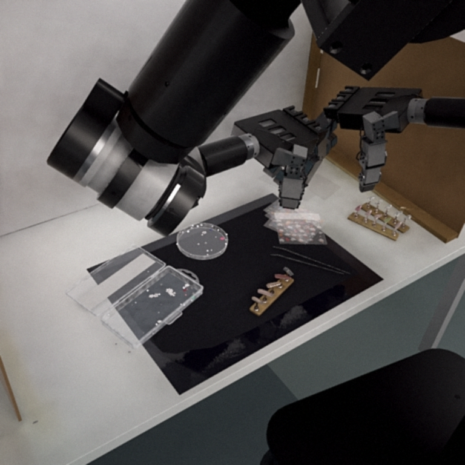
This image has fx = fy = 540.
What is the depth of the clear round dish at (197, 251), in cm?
106.9
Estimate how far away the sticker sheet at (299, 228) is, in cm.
116.4
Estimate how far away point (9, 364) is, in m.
0.827
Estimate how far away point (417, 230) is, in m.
1.151
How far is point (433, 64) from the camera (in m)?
1.051
